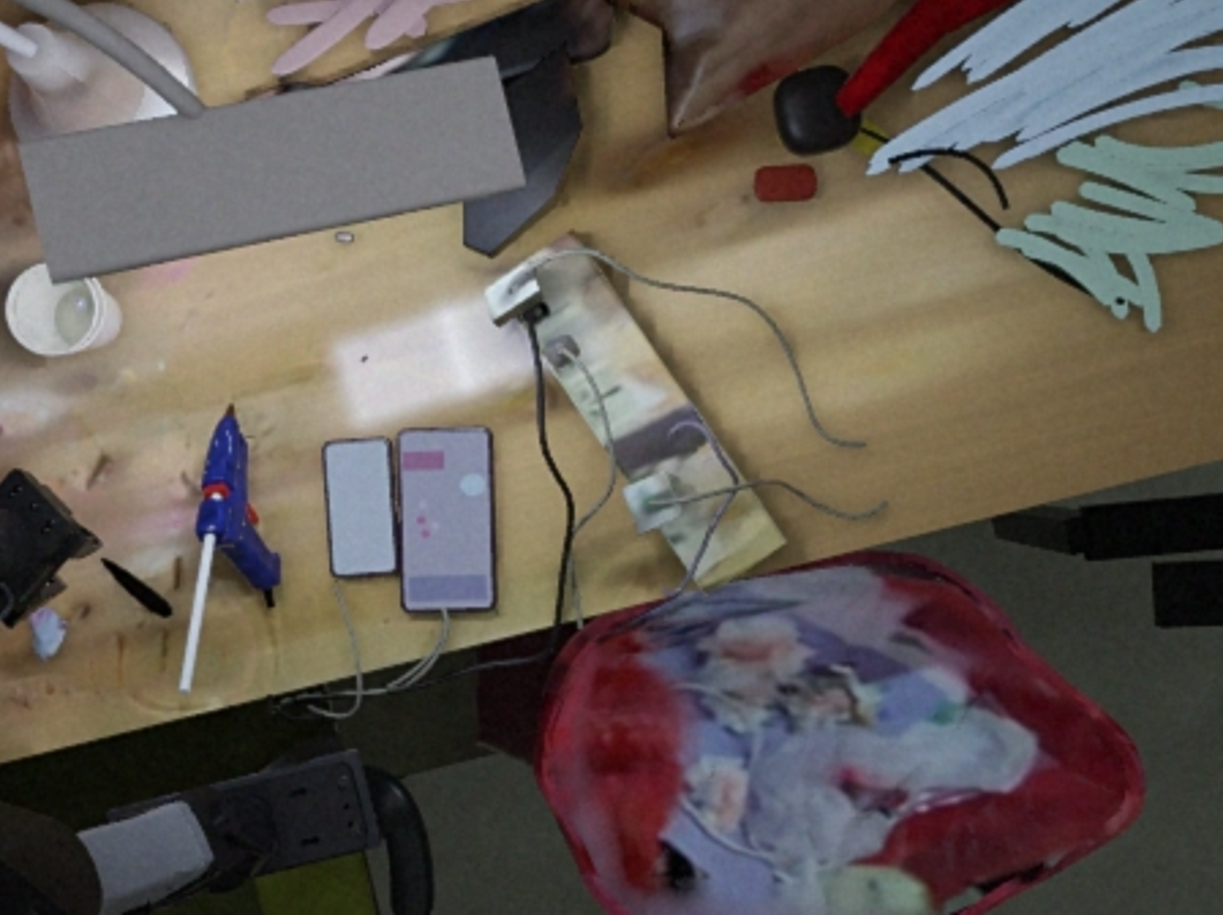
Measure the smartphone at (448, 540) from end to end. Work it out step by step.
Physical size ≈ 15.0 cm
Endpoints: (448, 428), (448, 612)
Size in the image = 612 - 428 = 184 px
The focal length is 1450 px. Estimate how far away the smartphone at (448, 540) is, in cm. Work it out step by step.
Distance = focal length × physical size / size in the image = 1450 × 15.0 / 184 = 118.2 cm
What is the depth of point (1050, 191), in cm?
117.7
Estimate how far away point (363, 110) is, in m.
0.82
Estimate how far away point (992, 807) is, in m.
1.45
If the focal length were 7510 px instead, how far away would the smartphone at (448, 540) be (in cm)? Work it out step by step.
Distance = focal length × physical size / size in the image = 7510 × 15.0 / 184 = 612.2 cm
